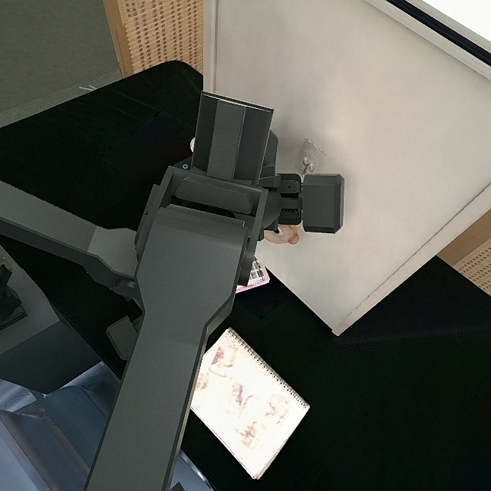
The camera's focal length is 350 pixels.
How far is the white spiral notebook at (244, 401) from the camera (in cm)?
59.9
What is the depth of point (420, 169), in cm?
33.7
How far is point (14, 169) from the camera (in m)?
0.782
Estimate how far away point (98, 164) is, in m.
0.832
